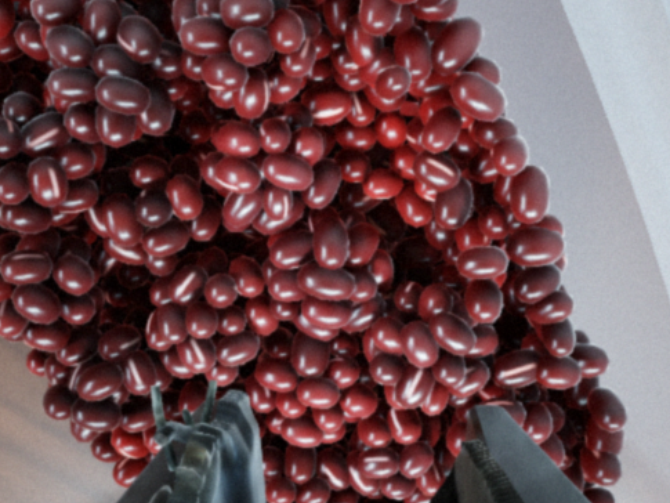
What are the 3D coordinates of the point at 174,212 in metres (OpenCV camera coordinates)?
(-0.024, -0.006, 0.133)

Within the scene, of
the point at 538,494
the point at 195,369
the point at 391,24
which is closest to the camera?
the point at 538,494

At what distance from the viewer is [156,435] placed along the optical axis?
69mm

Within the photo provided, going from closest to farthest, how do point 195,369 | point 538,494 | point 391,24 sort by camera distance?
point 538,494
point 391,24
point 195,369

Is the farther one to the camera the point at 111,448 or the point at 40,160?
the point at 111,448

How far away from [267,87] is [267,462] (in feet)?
0.209

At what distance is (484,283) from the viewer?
12.9 cm

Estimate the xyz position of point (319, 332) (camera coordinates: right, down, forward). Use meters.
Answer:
(-0.002, 0.013, 0.140)

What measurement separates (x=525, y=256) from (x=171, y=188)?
54 mm

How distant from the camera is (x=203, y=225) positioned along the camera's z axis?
5.33 inches

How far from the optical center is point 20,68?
0.134 m

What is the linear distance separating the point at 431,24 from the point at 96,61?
0.047 meters

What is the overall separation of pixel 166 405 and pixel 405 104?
6.3 cm

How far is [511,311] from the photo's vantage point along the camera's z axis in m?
0.143

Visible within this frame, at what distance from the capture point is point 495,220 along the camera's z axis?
0.133 metres

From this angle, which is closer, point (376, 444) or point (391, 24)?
point (391, 24)

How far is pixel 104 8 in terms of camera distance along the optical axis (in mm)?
118

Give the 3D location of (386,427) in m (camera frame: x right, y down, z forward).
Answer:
(0.008, 0.029, 0.145)

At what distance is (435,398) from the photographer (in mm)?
139

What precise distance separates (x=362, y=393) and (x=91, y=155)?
5.6 cm

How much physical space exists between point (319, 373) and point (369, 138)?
0.039m

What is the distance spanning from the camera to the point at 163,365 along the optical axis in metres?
0.142

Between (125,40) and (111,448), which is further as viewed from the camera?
(111,448)
